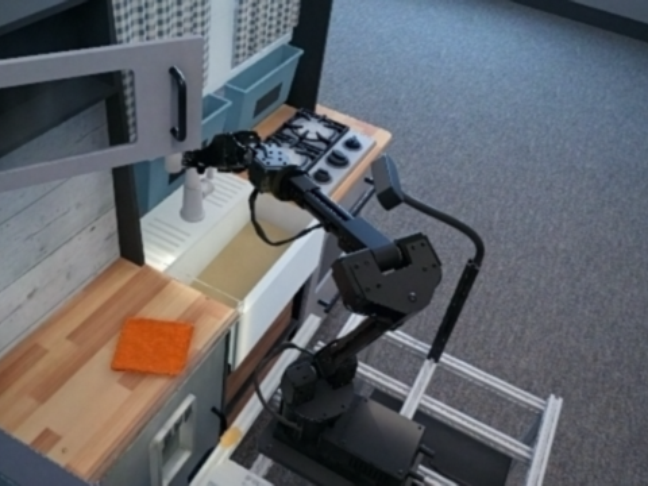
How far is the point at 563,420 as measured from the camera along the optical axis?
164.9 centimetres

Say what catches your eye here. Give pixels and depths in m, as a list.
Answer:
- orange cloth (165,343): 0.973 m
- microwave door (96,116): 0.692 m

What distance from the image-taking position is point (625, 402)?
172.4cm

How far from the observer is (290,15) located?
137.3cm

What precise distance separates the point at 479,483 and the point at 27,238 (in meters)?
0.774

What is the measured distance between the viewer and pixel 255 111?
136.2 centimetres

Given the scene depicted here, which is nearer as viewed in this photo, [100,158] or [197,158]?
[100,158]

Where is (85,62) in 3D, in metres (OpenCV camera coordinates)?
(-0.249, -0.188, 0.642)

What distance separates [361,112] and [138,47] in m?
2.069

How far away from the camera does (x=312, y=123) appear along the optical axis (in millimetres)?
1503

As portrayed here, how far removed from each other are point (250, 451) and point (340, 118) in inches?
33.00

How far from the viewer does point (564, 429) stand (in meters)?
1.628

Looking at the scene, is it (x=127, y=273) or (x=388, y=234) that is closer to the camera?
(x=127, y=273)

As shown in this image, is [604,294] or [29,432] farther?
[604,294]

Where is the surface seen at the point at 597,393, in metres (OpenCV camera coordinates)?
(0.745, 0.411, 1.733)

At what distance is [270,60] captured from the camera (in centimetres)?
141.1

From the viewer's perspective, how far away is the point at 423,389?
3.264 feet

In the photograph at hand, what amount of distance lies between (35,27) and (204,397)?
67.1cm
